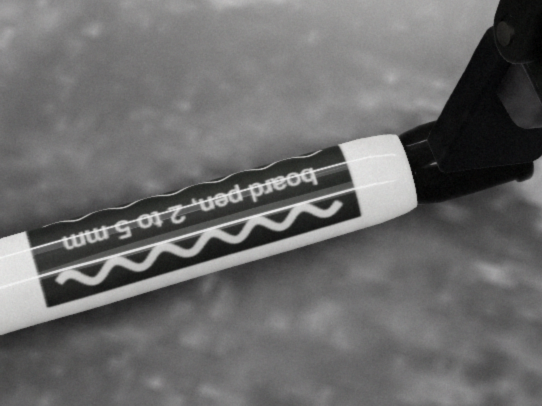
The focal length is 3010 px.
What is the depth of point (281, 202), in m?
0.586
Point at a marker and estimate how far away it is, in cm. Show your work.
Location: (353, 195)
Endpoints: (186, 187), (211, 272)
Size in the image = sqrt((211 - 186)^2 + (272 - 187)^2) = 89 px
True size: about 1.7 cm
Distance = focal length * true size / size in the image = 3010 * 1.7 / 89 = 57.5 cm
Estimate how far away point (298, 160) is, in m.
0.591
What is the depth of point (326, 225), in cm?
58.9
